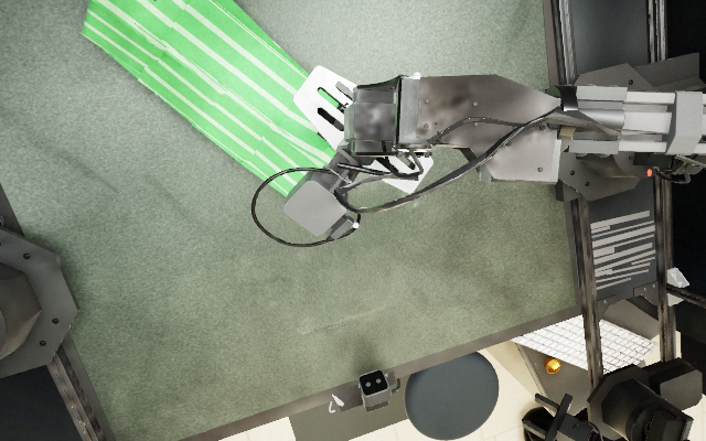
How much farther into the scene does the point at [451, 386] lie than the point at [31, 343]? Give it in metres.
0.563
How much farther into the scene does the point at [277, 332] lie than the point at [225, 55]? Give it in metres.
0.161
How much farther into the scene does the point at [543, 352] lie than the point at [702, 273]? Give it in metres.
0.331
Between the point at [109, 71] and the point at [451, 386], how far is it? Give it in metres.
1.029
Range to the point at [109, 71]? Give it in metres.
0.568
